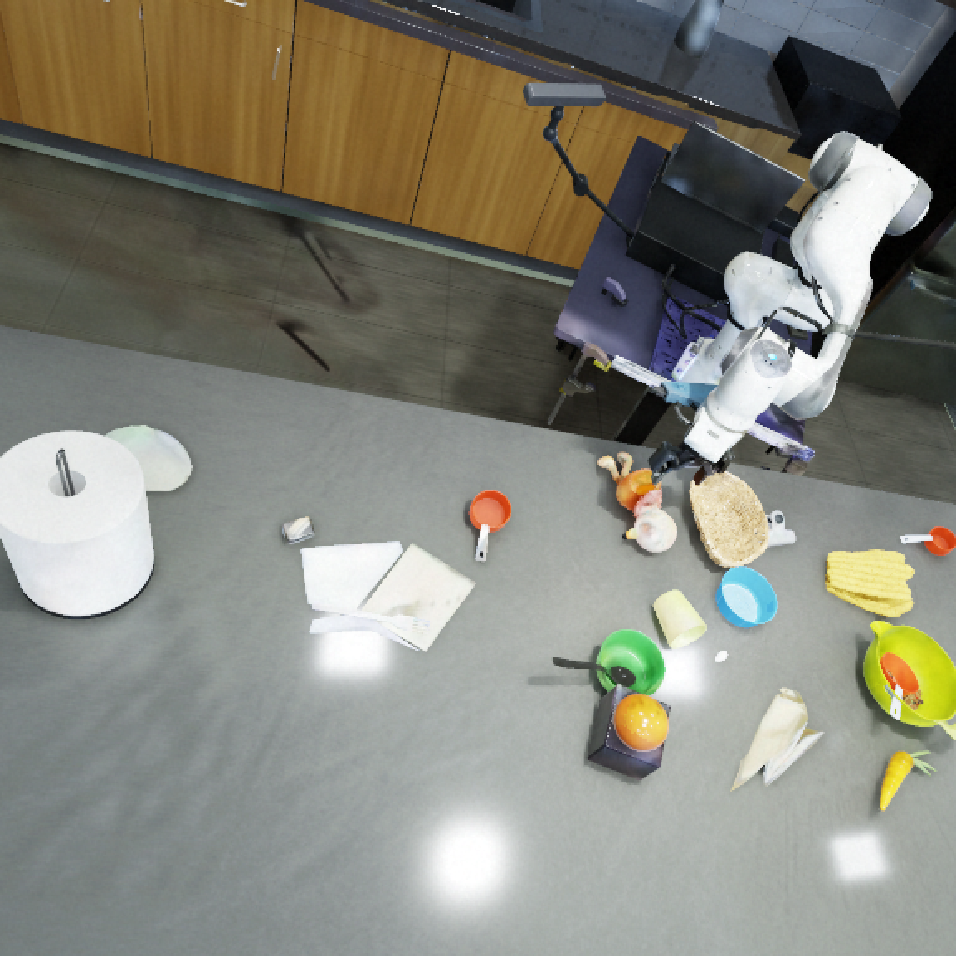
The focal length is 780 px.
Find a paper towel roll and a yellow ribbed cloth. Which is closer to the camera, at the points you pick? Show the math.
Paper towel roll: pixel (77, 571), depth: about 98.2 cm
Yellow ribbed cloth: pixel (865, 585), depth: about 160.1 cm
Comparison: 98.2 < 160.1
Closer: paper towel roll
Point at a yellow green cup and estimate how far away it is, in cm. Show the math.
Location: (668, 606)
Edges: (666, 592), (691, 642)
Apparent size = sqrt((691 - 666)^2 + (642 - 592)^2) = 56 px
Actual size: about 10.5 cm
Distance from the camera = focal length * actual size / apparent size = 780 * 10.5 / 56 = 146.2 cm
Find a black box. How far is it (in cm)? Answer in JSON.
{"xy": [641, 749], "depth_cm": 116.8}
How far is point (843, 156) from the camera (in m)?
1.31
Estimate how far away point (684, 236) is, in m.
2.14
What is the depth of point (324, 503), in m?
1.32
